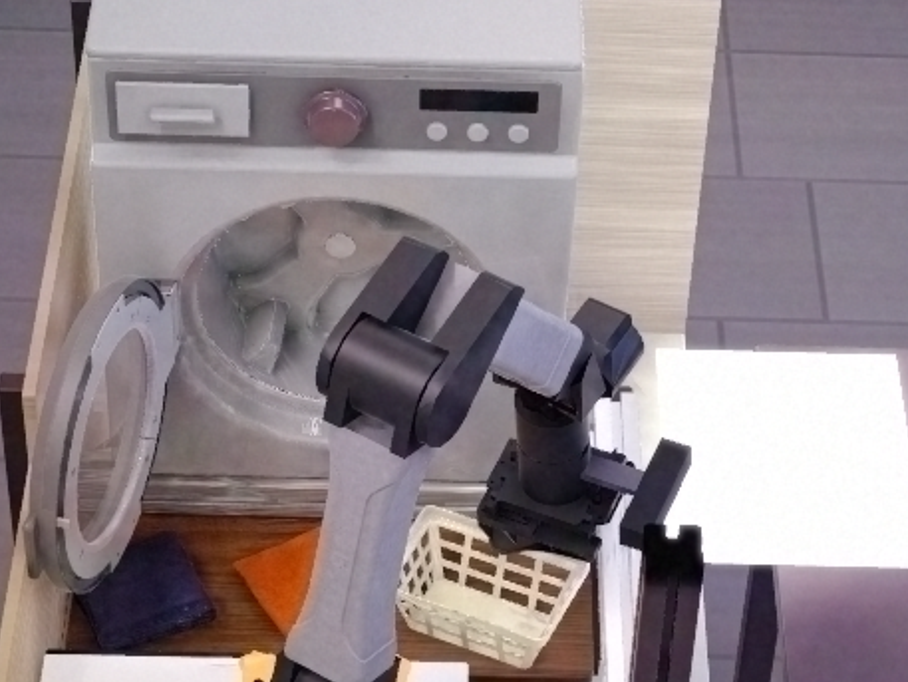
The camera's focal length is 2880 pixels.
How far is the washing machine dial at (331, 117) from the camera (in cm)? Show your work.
True size ~ 4.8 cm
Endpoints: (302, 117), (365, 117)
Apparent size = 365 - 302 = 63 px
Distance = focal length * true size / apparent size = 2880 * 4.8 / 63 = 219.4 cm
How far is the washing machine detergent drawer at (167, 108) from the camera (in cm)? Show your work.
True size ~ 9.9 cm
Endpoints: (117, 107), (248, 110)
Apparent size = sqrt((248 - 117)**2 + (110 - 107)**2) = 131 px
Distance = focal length * true size / apparent size = 2880 * 9.9 / 131 = 217.6 cm
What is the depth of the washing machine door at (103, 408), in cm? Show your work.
True size ~ 24.6 cm
Endpoints: (67, 592), (130, 274)
Apparent size = sqrt((130 - 67)**2 + (592 - 274)**2) = 324 px
Distance = focal length * true size / apparent size = 2880 * 24.6 / 324 = 218.7 cm
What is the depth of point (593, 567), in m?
2.441
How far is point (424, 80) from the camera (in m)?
2.189
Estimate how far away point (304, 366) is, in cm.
246.0
